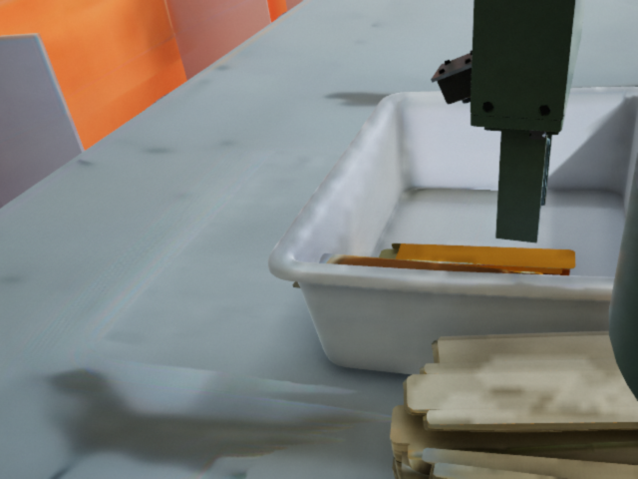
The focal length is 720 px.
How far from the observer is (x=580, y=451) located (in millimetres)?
309

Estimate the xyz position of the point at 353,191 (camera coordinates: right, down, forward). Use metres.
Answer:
(0.027, -0.038, 0.564)

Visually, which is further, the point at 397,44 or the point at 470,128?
the point at 397,44

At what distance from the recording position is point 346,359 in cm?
48.3

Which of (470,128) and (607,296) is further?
(470,128)

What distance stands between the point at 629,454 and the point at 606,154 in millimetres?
391

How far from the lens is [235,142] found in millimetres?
888

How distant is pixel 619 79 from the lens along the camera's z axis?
89.6 centimetres

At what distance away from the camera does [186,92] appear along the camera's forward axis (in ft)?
3.60

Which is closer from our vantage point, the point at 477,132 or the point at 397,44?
the point at 477,132

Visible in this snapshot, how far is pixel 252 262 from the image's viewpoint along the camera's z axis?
63.0 centimetres

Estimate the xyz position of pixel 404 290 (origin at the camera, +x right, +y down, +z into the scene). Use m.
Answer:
(0.051, 0.031, 0.428)

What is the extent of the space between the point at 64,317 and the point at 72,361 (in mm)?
66

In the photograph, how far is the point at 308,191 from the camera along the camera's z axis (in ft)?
2.43

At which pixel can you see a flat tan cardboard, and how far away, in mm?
[584, 383], 330 mm

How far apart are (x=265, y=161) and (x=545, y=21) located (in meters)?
0.54

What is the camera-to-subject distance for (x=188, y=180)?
807mm

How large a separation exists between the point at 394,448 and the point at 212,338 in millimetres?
242
